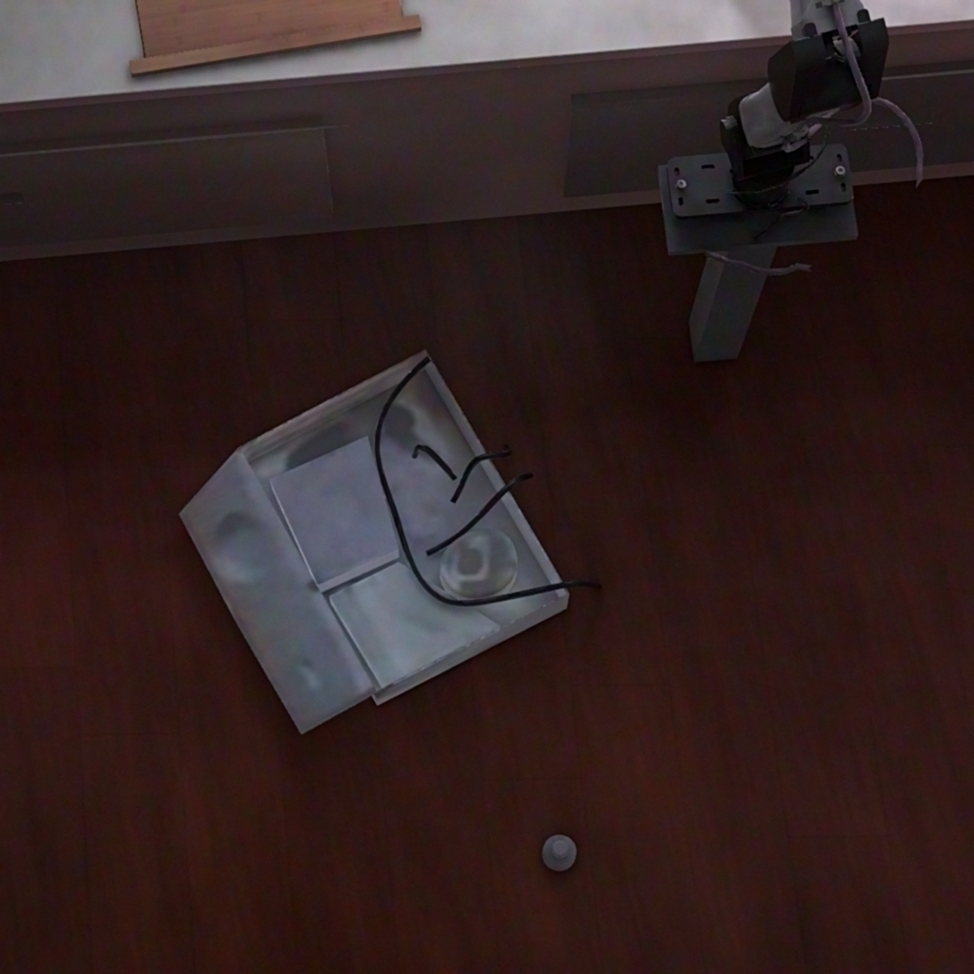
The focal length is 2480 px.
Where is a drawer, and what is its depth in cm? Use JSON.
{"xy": [260, 155], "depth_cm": 296.0}
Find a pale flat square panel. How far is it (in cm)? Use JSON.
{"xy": [342, 495], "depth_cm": 309.0}
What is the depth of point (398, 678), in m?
3.03
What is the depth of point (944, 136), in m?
3.11
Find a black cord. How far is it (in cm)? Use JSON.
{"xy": [426, 360], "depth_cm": 311.0}
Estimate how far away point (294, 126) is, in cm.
290.9
